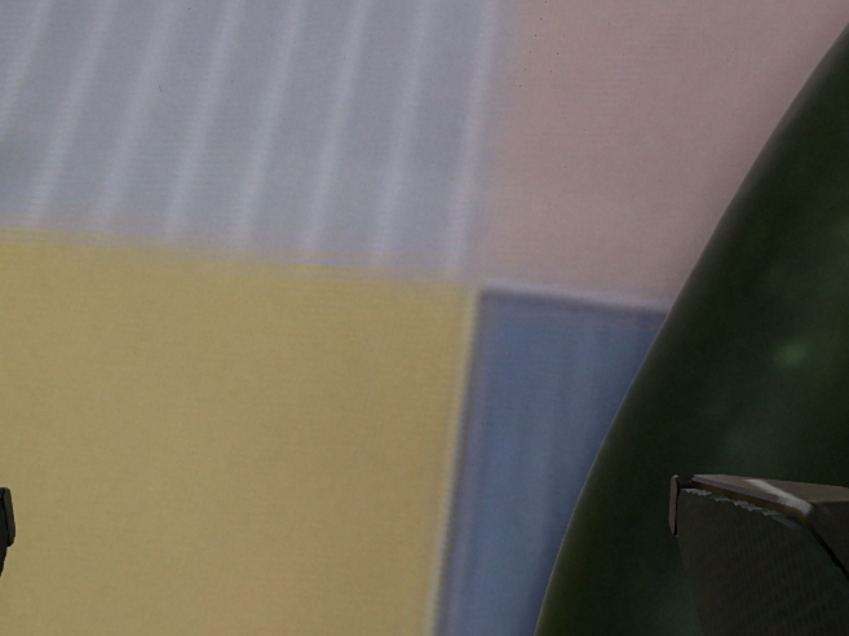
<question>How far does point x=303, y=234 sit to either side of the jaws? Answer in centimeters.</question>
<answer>1.0 centimetres left</answer>
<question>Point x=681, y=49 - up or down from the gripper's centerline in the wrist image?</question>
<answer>up</answer>
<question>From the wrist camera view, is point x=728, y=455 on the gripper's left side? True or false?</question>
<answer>false</answer>
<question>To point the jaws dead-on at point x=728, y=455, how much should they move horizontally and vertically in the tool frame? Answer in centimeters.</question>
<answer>5.0 centimetres right / 1.3 centimetres down</answer>
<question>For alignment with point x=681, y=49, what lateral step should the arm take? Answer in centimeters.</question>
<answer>6.5 centimetres right</answer>
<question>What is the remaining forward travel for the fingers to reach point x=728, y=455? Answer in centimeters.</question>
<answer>4.0 centimetres</answer>
